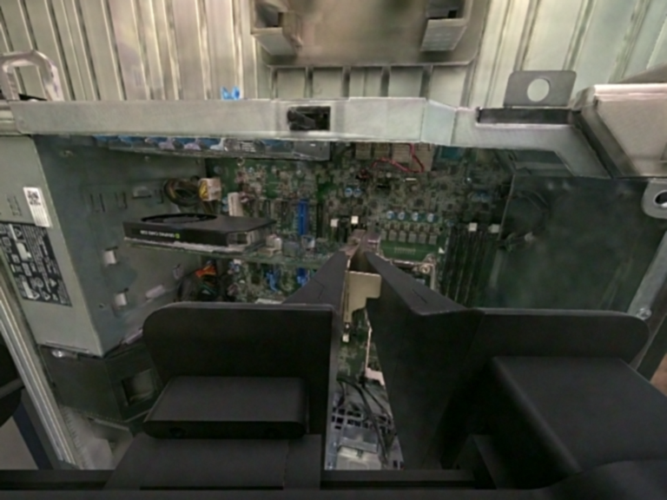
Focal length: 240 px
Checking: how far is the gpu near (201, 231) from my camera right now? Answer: 5.5in
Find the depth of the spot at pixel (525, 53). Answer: 9.0in
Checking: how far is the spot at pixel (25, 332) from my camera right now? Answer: 7.9in
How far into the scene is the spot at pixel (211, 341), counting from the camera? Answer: 1.5in
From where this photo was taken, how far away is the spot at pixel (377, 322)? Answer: 3.4in
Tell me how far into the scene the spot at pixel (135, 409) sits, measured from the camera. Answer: 8.7in
